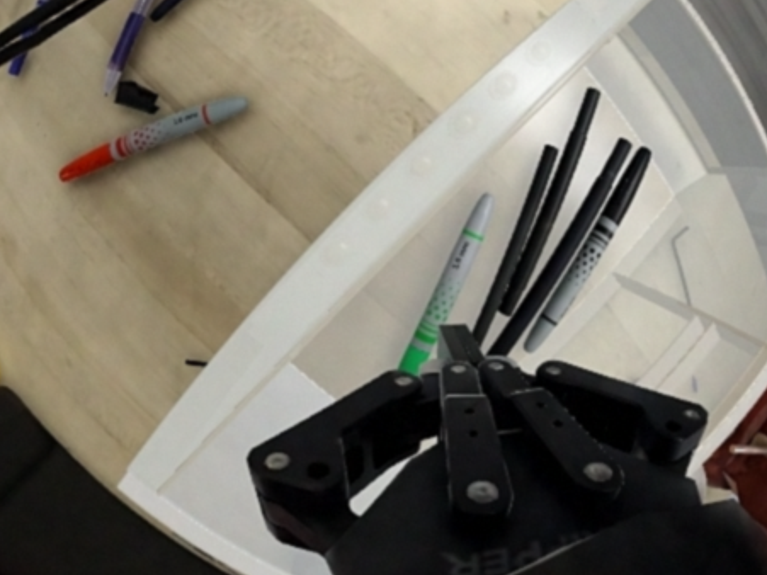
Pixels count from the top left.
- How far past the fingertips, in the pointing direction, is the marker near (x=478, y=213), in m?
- 0.029 m
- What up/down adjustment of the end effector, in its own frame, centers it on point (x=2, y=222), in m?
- 0.063 m up
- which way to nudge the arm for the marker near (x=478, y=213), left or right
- right
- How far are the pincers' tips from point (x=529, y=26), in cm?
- 17.3 cm
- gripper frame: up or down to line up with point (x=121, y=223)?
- up
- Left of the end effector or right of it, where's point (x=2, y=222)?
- left
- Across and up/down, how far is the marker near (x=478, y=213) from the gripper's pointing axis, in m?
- 0.017 m right, 0.055 m up
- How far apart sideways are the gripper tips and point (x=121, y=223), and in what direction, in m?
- 0.186 m left
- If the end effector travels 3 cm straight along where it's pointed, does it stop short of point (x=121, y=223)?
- yes
